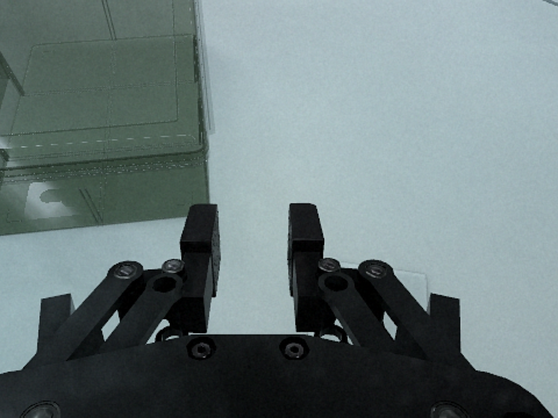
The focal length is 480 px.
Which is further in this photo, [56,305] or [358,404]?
[56,305]

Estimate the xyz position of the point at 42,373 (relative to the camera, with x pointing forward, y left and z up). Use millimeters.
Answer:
(75, 38, -26)

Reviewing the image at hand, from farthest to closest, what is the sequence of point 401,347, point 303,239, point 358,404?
1. point 303,239
2. point 401,347
3. point 358,404

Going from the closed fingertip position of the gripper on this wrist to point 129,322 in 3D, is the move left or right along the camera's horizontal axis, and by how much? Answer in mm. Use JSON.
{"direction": "left", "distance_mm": 21}

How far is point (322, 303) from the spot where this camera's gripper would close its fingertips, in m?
0.034

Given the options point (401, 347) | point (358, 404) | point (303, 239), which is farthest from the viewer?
point (303, 239)

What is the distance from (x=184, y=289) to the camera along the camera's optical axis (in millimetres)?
103

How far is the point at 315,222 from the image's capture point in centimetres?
12.0

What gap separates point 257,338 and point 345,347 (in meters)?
0.015

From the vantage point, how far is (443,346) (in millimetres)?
87

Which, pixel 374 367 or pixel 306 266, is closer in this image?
pixel 374 367

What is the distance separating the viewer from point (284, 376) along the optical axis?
7.6 cm

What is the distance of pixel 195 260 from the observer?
0.112 m

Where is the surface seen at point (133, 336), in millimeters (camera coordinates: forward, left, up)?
(87, 27, -23)

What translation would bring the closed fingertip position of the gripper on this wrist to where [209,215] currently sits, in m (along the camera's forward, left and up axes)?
(-0.009, 0.011, 0.005)

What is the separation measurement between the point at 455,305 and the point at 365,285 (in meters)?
0.018

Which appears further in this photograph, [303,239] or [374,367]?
[303,239]

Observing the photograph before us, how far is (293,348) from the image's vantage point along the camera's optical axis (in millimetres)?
82

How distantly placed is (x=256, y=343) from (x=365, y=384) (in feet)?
0.063

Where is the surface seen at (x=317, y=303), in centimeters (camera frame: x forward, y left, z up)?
(10.4, -0.8, -2.0)

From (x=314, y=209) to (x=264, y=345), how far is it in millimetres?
51

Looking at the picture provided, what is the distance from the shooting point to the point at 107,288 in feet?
0.321

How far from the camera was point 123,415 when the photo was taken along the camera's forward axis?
70 mm

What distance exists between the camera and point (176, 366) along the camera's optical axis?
0.254 feet
